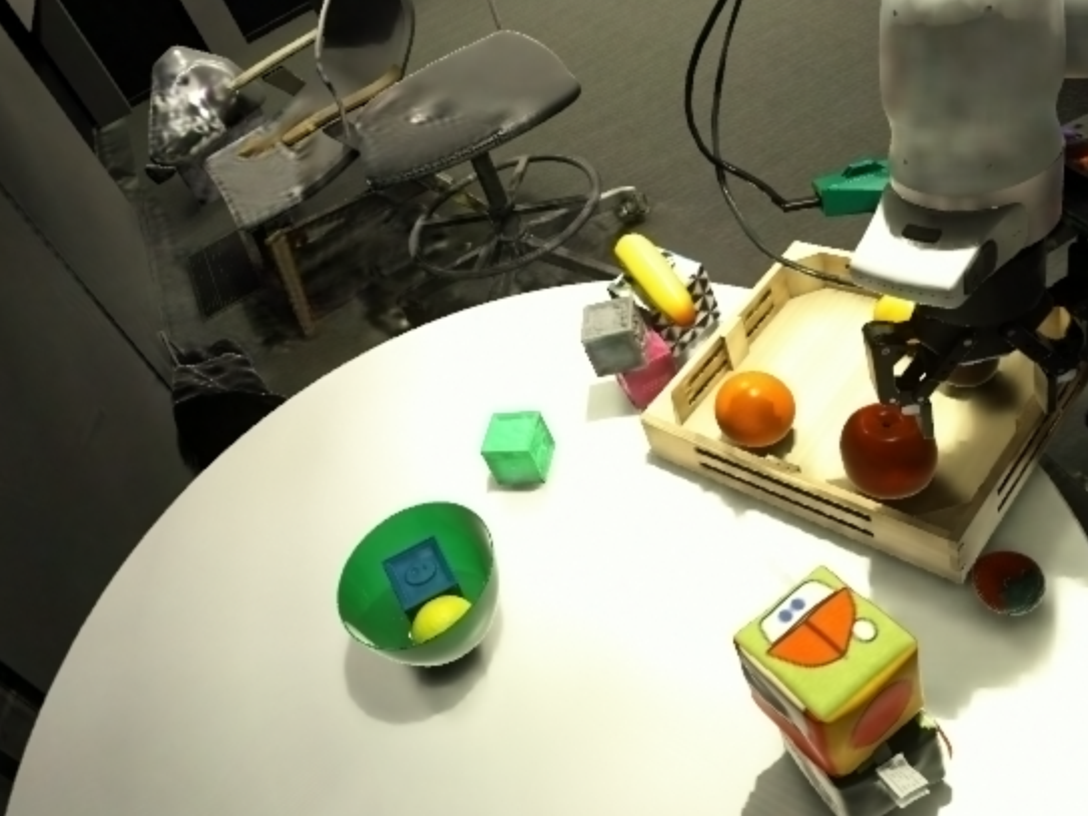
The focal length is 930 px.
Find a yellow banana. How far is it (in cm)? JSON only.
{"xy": [628, 249], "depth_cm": 99.4}
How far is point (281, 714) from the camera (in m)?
0.864
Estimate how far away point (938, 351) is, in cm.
61.6
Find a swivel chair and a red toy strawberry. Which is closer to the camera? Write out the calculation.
Swivel chair: at (437, 95), depth: about 210.5 cm
Red toy strawberry: at (1010, 586), depth: about 65.7 cm
Comparison: 65.7 < 210.5
Answer: red toy strawberry
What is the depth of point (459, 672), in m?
0.824
